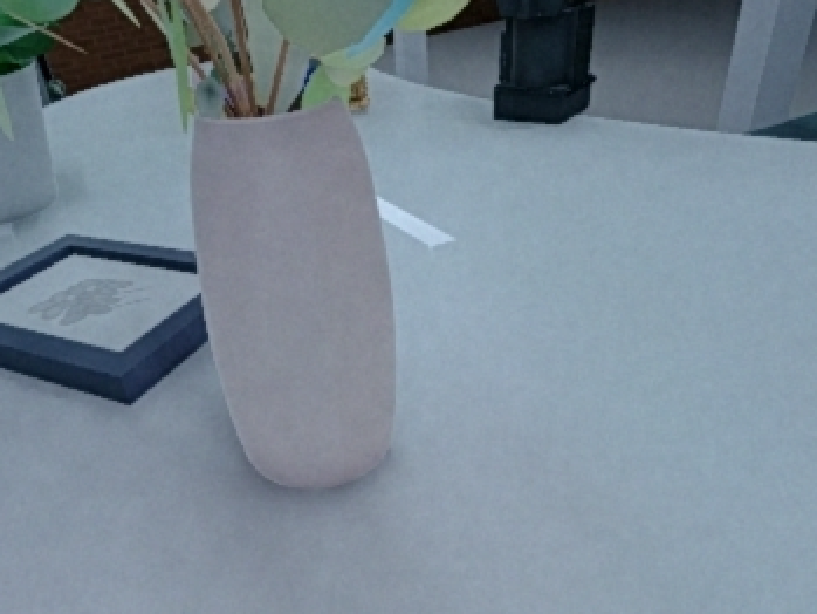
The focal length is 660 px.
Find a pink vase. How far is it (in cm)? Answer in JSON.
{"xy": [282, 265], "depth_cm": 17.8}
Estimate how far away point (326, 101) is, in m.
0.172
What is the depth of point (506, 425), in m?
0.245
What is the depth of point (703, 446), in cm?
22.5
